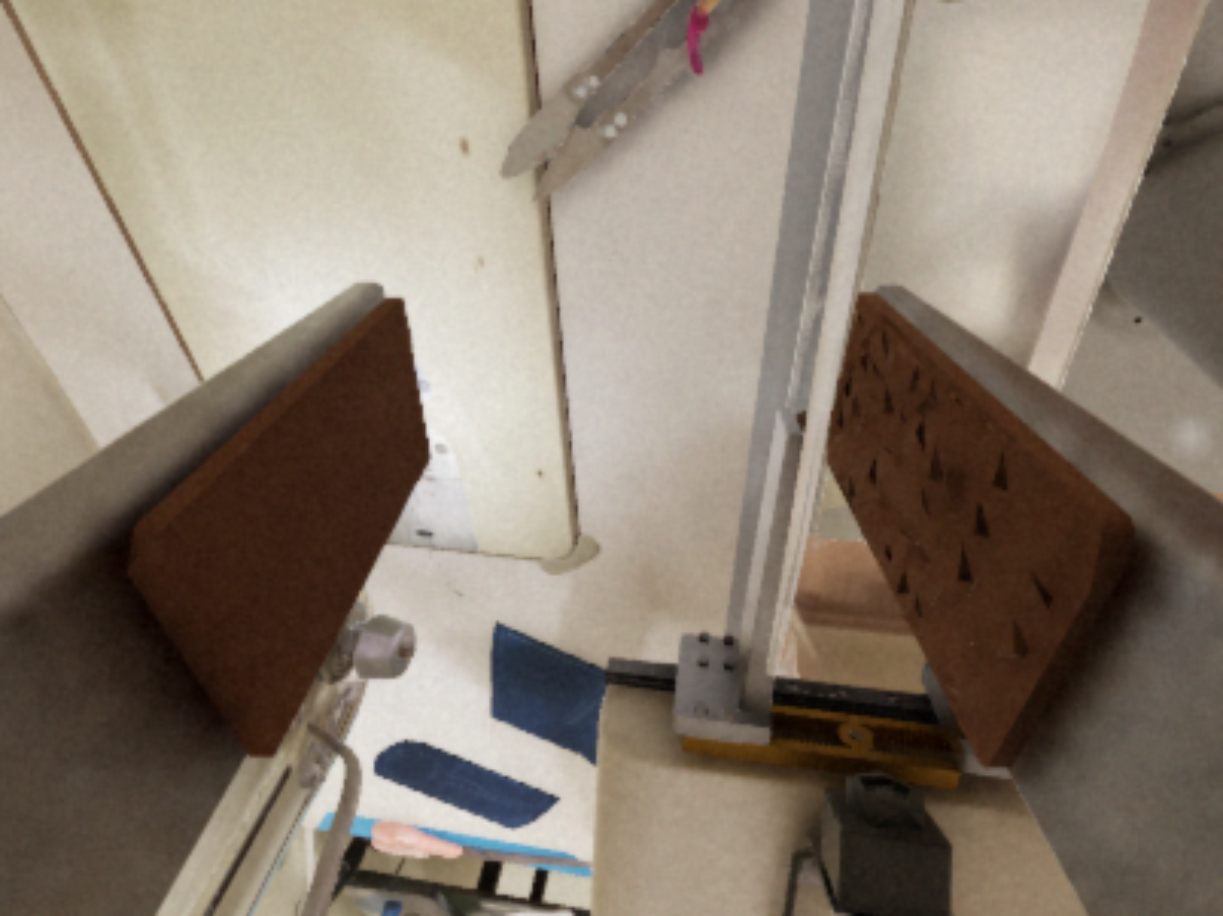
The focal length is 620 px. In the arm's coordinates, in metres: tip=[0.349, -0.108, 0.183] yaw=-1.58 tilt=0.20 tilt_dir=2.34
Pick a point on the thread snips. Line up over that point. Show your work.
Thread snips: at (713, 10)
Where the gripper would land: (694, 134)
Error right in the image: about 0.004 m
Error up in the image: about 0.034 m
Image right, in the arm's axes = (cos(yaw), sin(yaw)) = (cos(-1.58), sin(-1.58)) = (-0.009, -1.000)
Image up, in the arm's axes = (-sin(yaw), cos(yaw)) = (1.000, -0.009)
Move = error right * image right + error up * image up = 0.004 * (-0.009, -1.000) + 0.034 * (1.000, -0.009) = (0.034, -0.004) m
New position = tip + move = (0.349, -0.108) + (0.034, -0.004) = (0.383, -0.112) m
Length of the move = sqrt(0.034^2 + (-0.004)^2) = 0.034 m
Lined up to begin with (within 0.02 m)? 0.034 >= 0.02, so no
